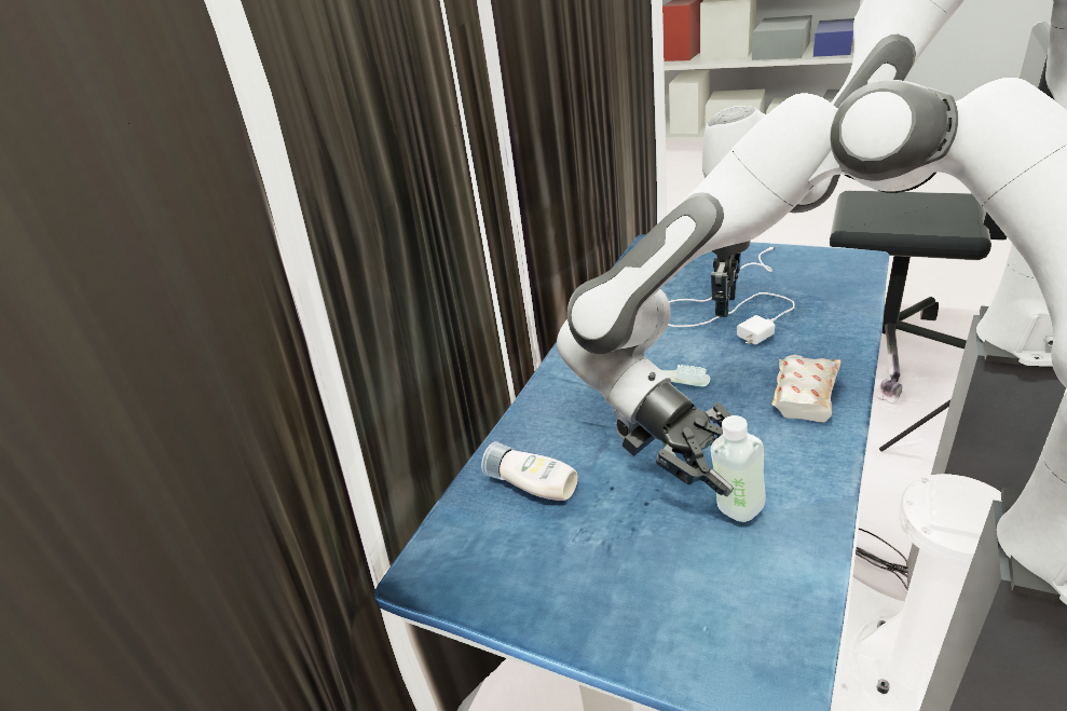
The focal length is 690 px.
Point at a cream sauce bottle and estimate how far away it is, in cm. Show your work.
Position in the image: (539, 482)
Edge pixels: (499, 462), (575, 487)
Apparent size = √((575 − 499)² + (487 − 462)²) = 80 px
Physical size ≈ 12.4 cm
Distance = focal length × physical size / apparent size = 690 × 12.4 / 80 = 107.0 cm
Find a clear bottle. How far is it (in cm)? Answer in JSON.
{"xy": [743, 504], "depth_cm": 93.5}
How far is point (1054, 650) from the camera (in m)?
0.880
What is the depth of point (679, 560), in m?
0.935
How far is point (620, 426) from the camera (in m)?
1.054
